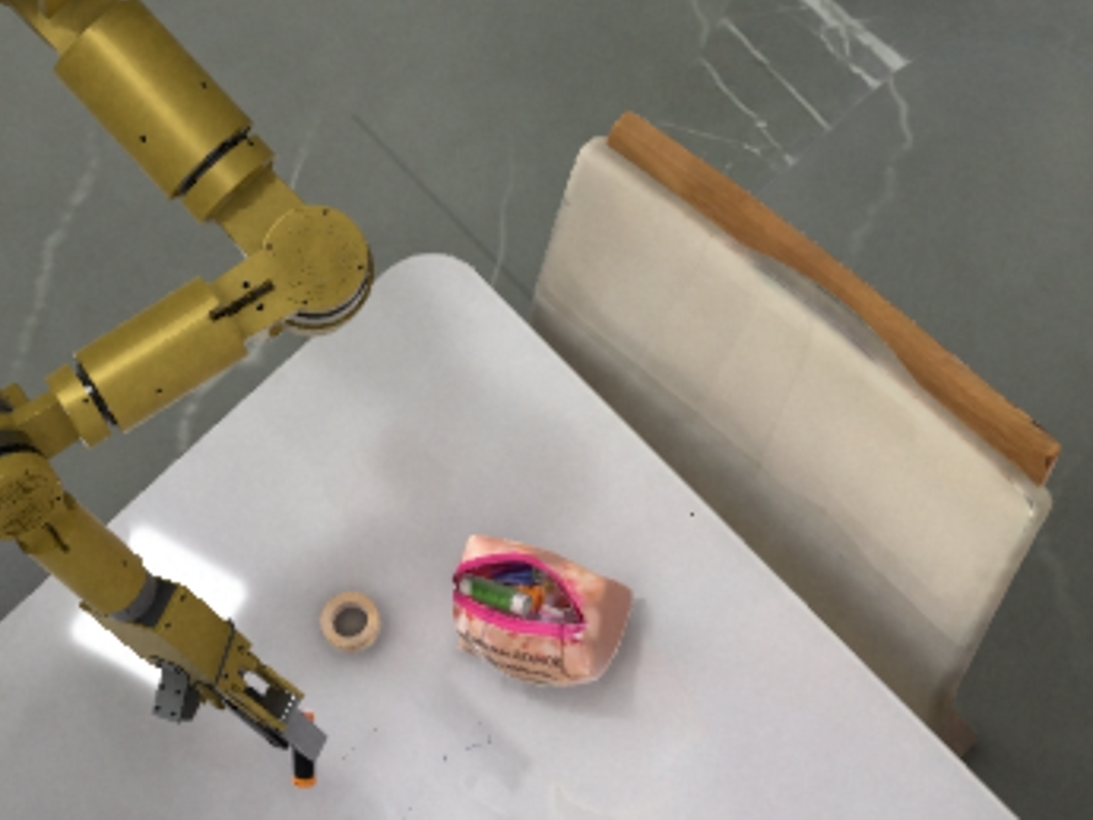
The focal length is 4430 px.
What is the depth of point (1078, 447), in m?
4.21
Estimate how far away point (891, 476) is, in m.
3.32
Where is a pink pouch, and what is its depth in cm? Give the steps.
Pixel: (527, 656)
Edge pixels: (514, 677), (555, 554)
Apparent span = sqrt((555 - 514)^2 + (677 - 554)^2) = 130 px
Physical span ≈ 9.7 cm
Depth = focal length * physical span / apparent span = 4430 * 9.7 / 130 = 330.5 cm
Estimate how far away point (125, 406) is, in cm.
304.6
